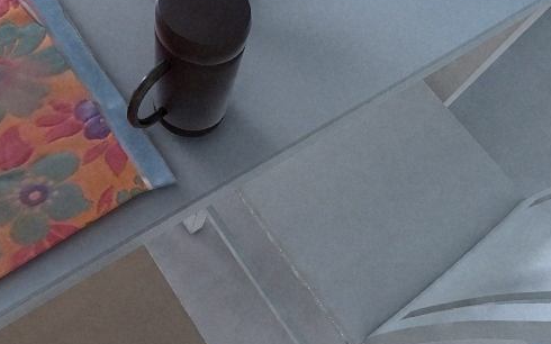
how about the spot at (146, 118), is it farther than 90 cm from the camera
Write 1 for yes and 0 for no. 0
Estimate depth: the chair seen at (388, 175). I'd estimate 83.3 cm.
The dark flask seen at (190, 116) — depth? It's roughly 39.9 cm from the lens.
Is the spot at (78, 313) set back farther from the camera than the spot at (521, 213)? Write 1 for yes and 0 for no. 0
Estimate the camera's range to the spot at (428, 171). It's 85.5 cm away.
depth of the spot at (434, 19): Approximately 57.0 cm.
